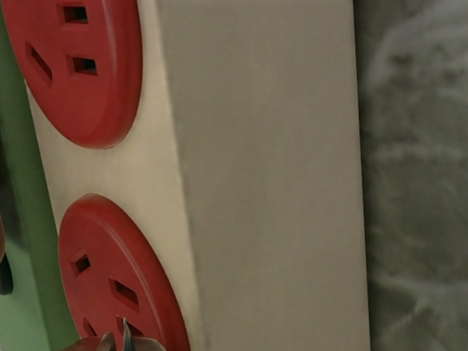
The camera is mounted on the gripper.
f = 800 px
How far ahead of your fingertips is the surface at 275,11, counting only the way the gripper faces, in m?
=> 0.022m
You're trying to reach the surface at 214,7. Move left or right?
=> right
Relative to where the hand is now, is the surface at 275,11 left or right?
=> right
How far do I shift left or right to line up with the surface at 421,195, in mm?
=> 39mm to the right
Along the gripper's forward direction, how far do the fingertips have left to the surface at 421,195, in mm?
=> 13mm
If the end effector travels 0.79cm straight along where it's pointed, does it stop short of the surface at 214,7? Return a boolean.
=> true
